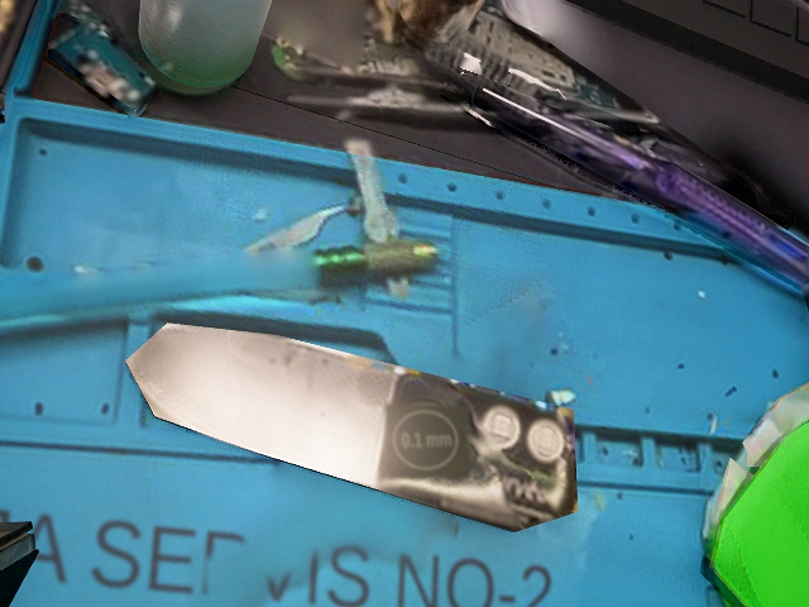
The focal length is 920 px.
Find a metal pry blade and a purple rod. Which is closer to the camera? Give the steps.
Metal pry blade: at (358, 401), depth ≈ 23.9 cm
Purple rod: at (748, 229), depth ≈ 29.0 cm
Depths: 23.9 < 29.0
Closer to the camera: metal pry blade
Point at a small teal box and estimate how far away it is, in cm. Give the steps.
Pixel: (79, 48)
Opposite edges: (53, 27), (155, 100)
Size in pixels = √((155 − 53)² + (100 − 27)²) = 125 px
True size ≈ 3.2 cm
Distance from the camera = focal length × true size ÷ size in pixels = 920 × 3.2 ÷ 125 = 23.6 cm
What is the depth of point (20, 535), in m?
0.151
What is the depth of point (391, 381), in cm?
24.3
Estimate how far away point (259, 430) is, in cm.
22.8
